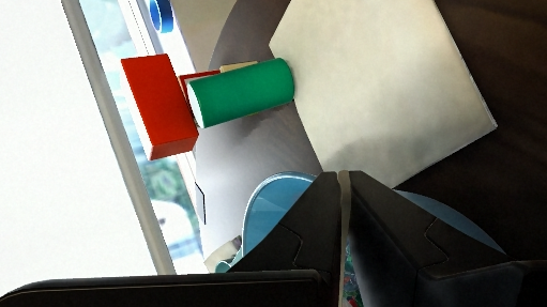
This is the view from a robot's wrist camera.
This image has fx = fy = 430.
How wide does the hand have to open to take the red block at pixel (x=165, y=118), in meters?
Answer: approximately 0.035 meters
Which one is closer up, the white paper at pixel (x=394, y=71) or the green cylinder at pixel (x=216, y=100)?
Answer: the white paper
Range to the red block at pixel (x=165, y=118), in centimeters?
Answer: approximately 26.5 centimeters
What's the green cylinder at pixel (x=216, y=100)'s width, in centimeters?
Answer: approximately 2.7 centimeters
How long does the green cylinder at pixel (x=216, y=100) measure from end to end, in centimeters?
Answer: approximately 6.4 centimeters
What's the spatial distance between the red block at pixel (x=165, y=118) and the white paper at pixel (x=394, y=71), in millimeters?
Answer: approximately 146 millimeters
